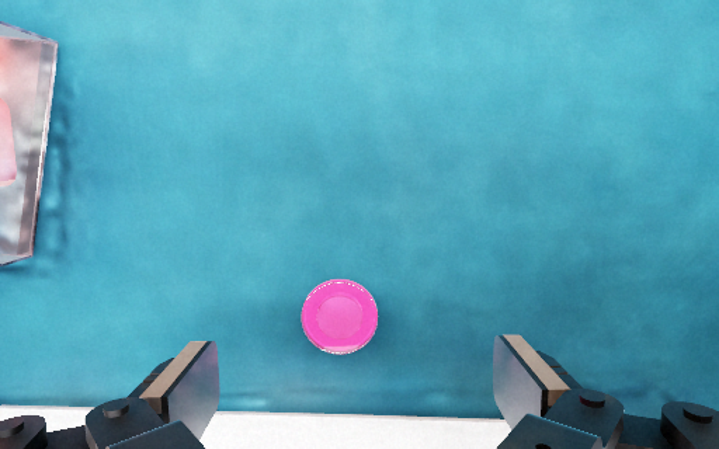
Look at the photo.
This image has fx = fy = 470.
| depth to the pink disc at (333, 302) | 18 centimetres |
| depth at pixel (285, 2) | 17 centimetres |
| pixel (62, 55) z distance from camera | 17 centimetres |
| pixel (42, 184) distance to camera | 18 centimetres |
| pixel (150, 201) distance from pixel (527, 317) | 16 centimetres |
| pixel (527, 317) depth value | 19 centimetres |
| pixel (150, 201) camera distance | 18 centimetres |
